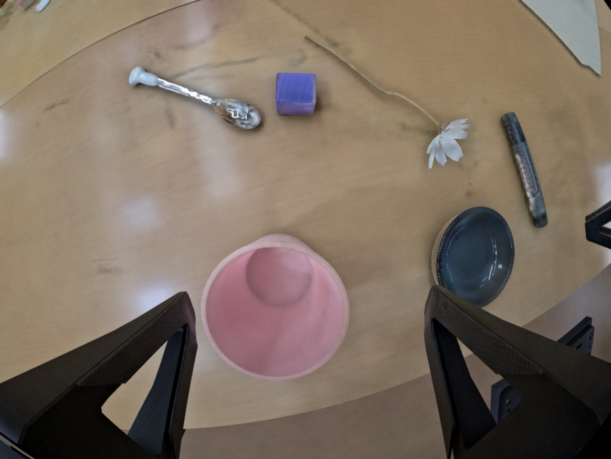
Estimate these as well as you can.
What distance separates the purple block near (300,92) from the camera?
20.7 centimetres.
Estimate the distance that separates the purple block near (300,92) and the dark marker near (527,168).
24.4 centimetres.
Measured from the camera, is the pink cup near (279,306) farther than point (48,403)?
Yes.
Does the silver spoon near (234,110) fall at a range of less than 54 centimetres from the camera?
Yes.
